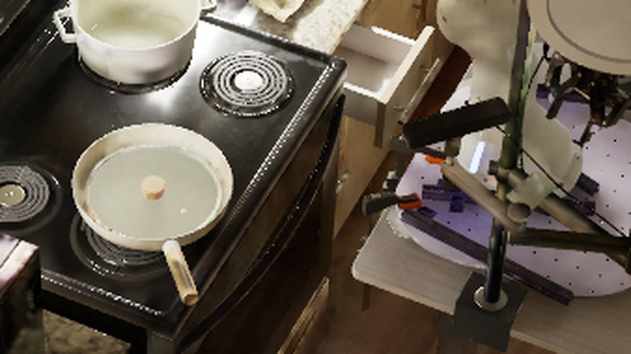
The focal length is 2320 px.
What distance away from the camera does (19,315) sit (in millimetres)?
3781

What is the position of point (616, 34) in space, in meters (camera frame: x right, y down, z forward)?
(0.300, -0.142, 2.307)

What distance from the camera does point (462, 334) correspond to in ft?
12.758

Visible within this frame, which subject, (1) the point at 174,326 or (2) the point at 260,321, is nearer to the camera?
(1) the point at 174,326

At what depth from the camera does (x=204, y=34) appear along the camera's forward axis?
178.62 inches

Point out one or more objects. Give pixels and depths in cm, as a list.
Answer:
- white pot (118, 4): 454.1 cm
- pan (105, 144): 425.4 cm
- cabinet door (391, 13): 504.6 cm

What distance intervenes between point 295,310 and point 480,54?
1130 mm

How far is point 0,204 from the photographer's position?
4191 mm

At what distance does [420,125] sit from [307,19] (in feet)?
4.144

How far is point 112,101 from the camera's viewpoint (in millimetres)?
4398

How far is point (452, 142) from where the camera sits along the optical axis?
11.455 feet

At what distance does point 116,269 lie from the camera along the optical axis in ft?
13.453

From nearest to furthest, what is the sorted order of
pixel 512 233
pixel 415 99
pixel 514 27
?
pixel 512 233
pixel 514 27
pixel 415 99

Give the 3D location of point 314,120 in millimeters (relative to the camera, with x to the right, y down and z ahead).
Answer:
(-2, -108, 4405)

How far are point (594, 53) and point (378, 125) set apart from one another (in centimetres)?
232.6

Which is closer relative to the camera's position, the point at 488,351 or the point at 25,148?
the point at 25,148

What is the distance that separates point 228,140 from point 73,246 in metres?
0.388

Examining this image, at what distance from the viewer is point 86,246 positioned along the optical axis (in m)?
4.160
